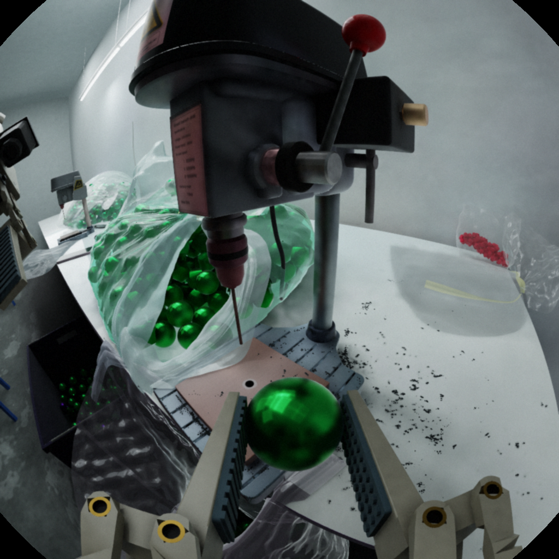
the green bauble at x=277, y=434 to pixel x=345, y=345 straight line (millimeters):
268
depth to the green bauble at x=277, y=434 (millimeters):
69
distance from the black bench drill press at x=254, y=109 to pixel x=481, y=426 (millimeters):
345
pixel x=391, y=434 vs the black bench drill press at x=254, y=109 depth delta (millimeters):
80
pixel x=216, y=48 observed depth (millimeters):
70
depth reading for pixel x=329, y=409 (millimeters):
76
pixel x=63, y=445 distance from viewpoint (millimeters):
398
